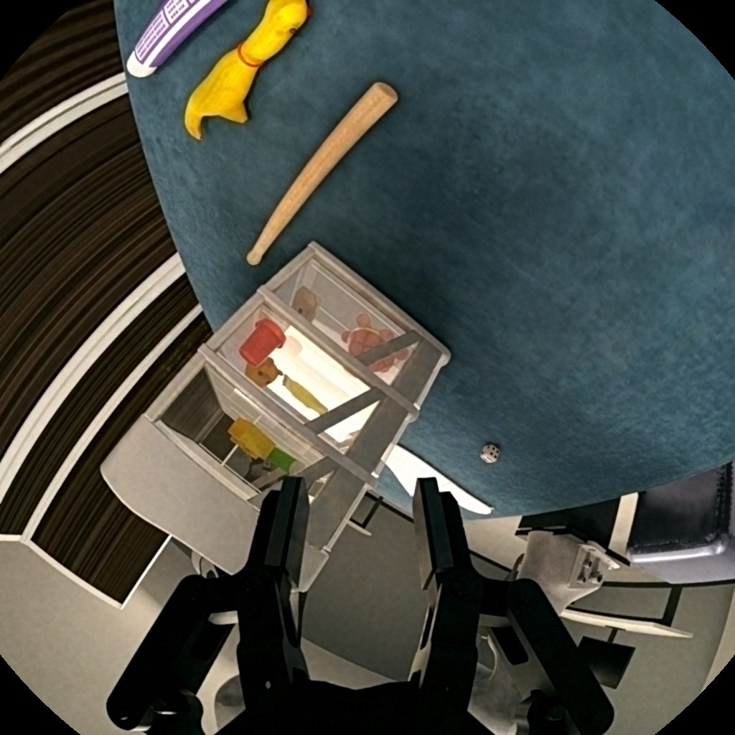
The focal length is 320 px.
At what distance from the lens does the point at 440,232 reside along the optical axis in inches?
7.31

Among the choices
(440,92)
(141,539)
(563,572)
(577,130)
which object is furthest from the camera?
(141,539)

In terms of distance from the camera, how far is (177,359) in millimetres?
1020

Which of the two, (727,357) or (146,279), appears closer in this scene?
(727,357)

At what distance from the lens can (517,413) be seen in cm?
28.0

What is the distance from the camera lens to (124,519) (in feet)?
2.724

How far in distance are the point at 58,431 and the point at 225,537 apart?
0.992m

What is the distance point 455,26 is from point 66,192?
2.166ft

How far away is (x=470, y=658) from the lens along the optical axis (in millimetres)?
51

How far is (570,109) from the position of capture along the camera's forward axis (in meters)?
0.088

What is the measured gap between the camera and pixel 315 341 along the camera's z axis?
0.231 metres

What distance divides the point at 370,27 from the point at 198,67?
0.517ft

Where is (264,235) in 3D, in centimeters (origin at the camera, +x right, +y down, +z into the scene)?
(-9.1, -11.6, 25.7)

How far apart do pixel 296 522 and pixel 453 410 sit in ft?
0.889

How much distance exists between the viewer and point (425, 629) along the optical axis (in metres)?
0.076

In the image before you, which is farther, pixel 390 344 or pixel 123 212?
pixel 123 212

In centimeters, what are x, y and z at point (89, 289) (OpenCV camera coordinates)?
(-68.3, -19.1, 56.5)

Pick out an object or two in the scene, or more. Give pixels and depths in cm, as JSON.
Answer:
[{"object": "yellow rubber chicken", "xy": [232, 76], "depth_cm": 12.9}]
